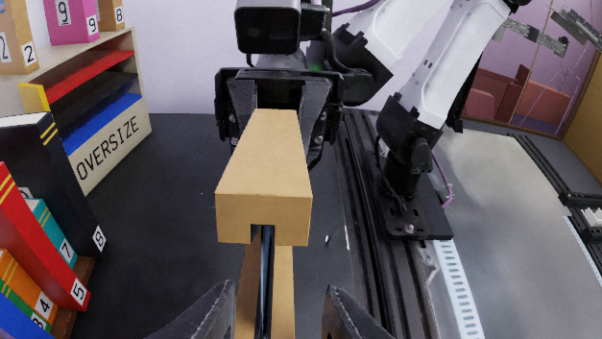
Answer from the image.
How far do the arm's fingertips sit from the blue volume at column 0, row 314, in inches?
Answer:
9.5 in
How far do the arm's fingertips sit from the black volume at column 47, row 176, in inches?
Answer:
11.7 in
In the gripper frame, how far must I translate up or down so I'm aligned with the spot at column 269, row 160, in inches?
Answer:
up: 1.6 in
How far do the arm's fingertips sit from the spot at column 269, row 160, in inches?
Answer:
1.8 in
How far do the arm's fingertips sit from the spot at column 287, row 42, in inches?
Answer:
6.5 in
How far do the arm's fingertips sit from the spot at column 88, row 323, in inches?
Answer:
13.2 in
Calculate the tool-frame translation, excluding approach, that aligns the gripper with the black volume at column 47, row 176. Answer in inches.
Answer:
left: 9.7 in and down: 0.7 in
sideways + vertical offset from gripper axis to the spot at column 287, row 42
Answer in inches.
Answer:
right: 0.1 in and up: 3.4 in
